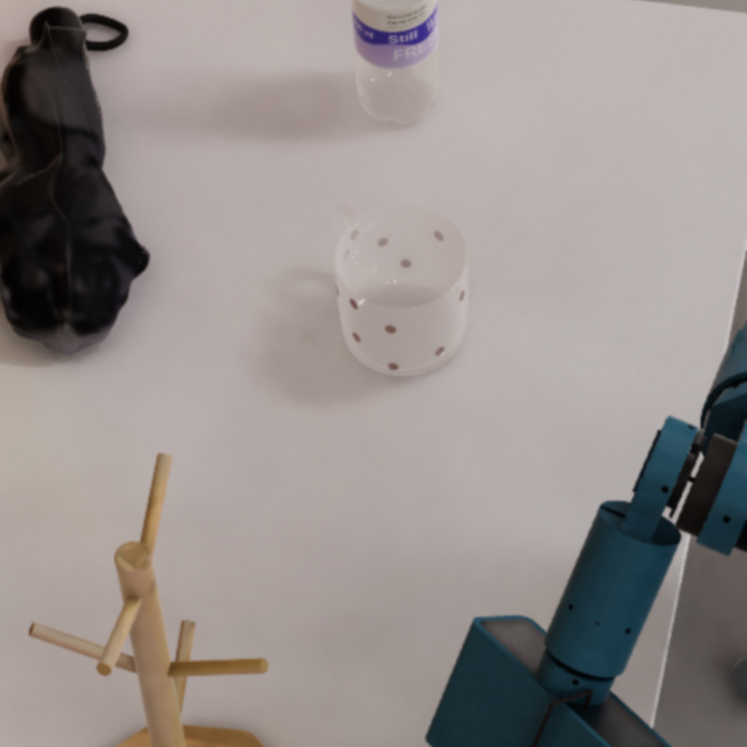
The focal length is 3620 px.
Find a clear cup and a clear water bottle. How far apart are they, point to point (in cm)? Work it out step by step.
Clear cup: pixel (395, 306), depth ≈ 254.7 cm
Clear water bottle: pixel (412, 56), depth ≈ 256.8 cm
Offset across the image ≈ 18.0 cm
Depth offset = 256.8 - 254.7 = 2.1 cm
Straight-line distance = √(offset across the image² + depth offset²) = √(18.0² + 2.1²) = 18.1 cm
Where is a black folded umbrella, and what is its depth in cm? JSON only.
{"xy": [44, 189], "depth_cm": 255.6}
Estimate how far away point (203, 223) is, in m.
2.614
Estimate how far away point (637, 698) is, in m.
2.361
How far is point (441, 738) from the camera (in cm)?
210.5
